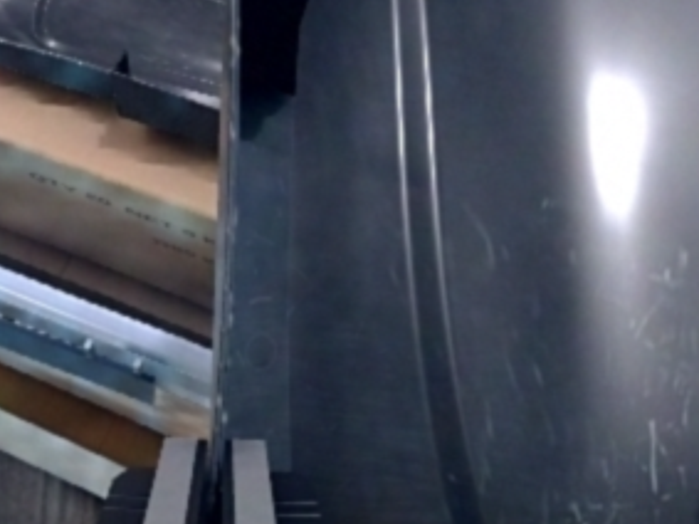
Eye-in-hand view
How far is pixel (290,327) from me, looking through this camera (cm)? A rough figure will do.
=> about 18 cm
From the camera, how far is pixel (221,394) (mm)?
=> about 142 mm
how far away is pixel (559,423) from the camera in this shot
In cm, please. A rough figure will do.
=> about 19 cm
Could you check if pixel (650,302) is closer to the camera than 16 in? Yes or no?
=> yes
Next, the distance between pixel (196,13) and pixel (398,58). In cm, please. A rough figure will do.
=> about 37 cm
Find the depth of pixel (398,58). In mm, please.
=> about 208 mm
